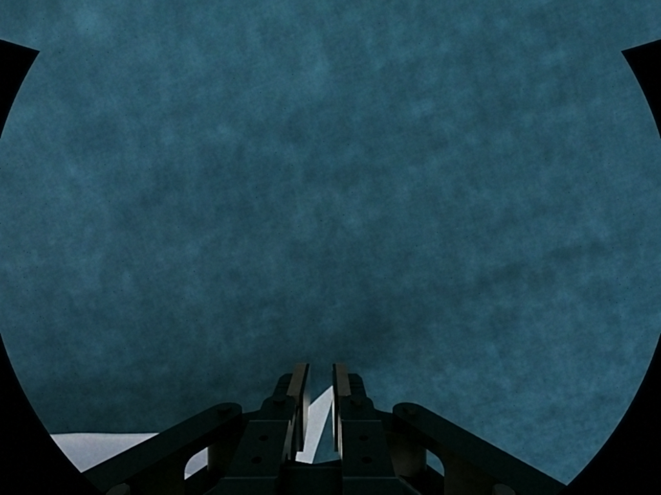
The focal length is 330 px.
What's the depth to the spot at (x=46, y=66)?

around 6.5 inches

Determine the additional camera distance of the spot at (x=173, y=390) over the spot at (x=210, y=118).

around 1.0 inches

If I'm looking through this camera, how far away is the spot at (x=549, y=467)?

around 7.3 inches

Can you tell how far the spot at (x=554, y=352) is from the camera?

around 6.8 inches

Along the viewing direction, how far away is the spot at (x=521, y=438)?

around 7.2 inches

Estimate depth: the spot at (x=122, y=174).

around 6.8 inches

